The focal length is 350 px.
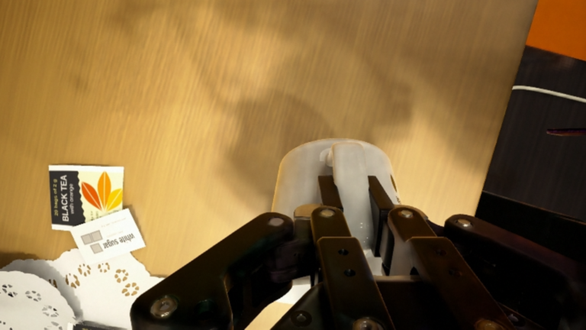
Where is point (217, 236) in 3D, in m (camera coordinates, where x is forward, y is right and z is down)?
(0.305, -0.066, 0.062)

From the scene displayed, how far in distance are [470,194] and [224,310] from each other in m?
0.274

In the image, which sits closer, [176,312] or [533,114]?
[176,312]

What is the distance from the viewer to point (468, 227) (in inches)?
4.73

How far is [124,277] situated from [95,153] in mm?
111

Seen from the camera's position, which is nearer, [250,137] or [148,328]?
[148,328]

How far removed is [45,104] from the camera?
300 mm

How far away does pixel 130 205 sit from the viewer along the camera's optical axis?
0.304m

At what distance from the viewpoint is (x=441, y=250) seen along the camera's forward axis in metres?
0.098

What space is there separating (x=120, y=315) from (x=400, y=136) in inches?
11.36

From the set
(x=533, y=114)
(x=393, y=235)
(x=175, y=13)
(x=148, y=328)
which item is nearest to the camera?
(x=148, y=328)

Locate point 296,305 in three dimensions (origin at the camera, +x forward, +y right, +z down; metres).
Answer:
(0.088, 0.001, 0.035)

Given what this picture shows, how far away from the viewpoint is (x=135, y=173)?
302mm

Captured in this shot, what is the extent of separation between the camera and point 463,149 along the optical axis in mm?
296

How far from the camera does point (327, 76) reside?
0.294 m

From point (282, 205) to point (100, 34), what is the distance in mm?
224

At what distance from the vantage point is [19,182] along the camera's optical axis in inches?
11.99
